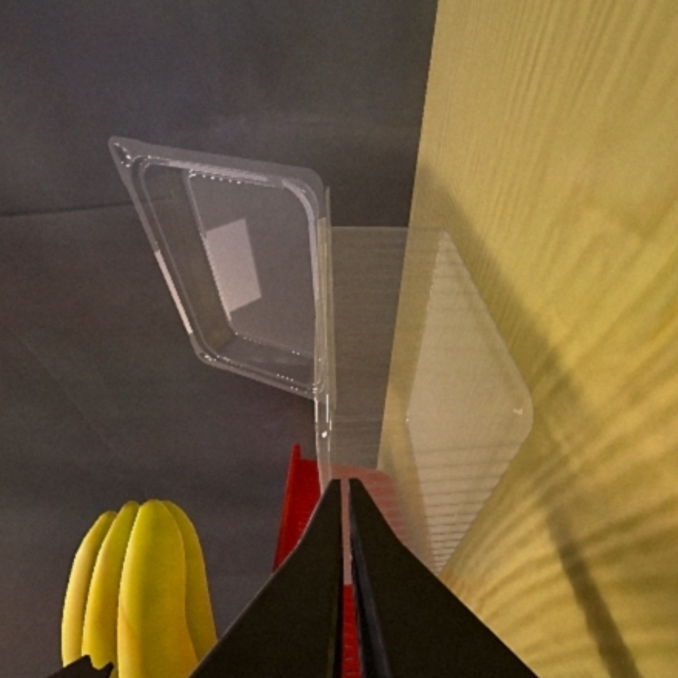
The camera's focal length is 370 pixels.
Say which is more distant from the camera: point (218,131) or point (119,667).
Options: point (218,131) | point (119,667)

point (218,131)

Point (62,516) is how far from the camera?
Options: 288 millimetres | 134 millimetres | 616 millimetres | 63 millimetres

616 millimetres

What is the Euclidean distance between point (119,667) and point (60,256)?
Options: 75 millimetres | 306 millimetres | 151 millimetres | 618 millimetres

306 millimetres

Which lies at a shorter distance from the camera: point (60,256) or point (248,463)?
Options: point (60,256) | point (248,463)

point (60,256)

